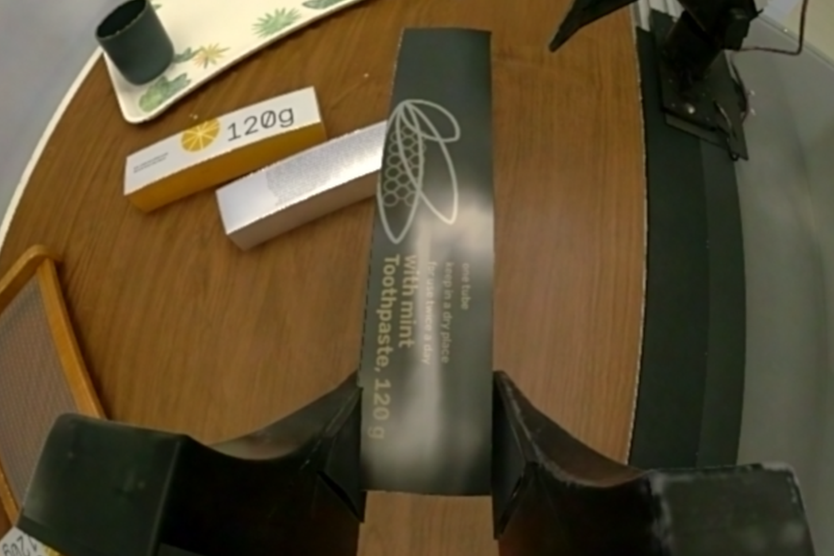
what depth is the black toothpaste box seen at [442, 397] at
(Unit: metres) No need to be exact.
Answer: 0.12m
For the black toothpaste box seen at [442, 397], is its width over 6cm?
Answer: no
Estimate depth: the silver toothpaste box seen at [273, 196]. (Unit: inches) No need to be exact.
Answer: 12in
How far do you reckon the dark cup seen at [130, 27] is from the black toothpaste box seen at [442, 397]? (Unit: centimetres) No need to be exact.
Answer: 47cm
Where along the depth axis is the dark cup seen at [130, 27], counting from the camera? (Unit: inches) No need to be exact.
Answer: 10in
